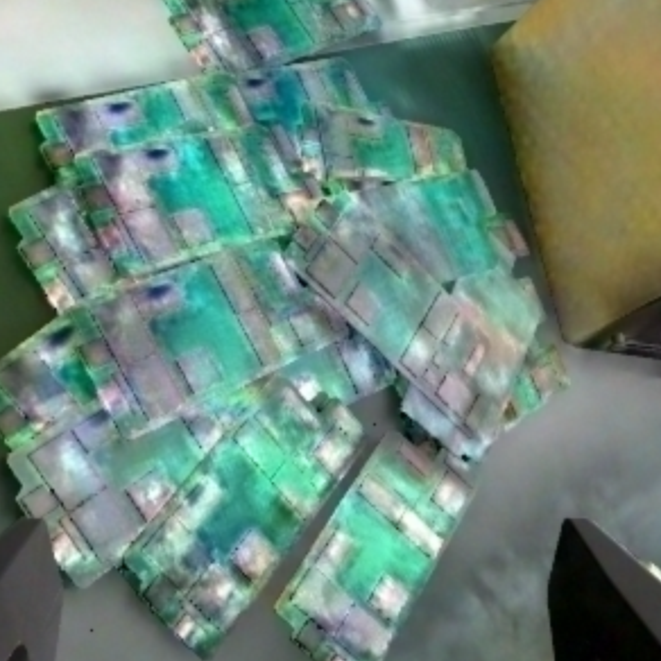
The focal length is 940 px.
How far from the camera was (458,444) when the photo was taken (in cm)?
31.9

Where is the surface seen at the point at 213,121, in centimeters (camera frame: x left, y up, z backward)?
(3.9, 6.8, -32.3)

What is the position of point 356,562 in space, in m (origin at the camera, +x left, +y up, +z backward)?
(-0.008, -0.073, -0.286)

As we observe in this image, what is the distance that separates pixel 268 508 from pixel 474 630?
0.287ft

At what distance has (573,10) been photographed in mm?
396

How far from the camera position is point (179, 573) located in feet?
0.811

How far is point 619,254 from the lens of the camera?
36.5 centimetres

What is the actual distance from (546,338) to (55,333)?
0.205 meters

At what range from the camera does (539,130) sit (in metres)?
0.405

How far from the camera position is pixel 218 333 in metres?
0.278

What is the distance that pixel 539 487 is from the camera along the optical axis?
0.347 metres

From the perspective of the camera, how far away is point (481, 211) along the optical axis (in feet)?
1.191

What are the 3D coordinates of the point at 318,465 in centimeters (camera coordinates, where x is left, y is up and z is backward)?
(0.4, -4.2, -28.7)

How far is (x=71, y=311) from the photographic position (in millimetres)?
252
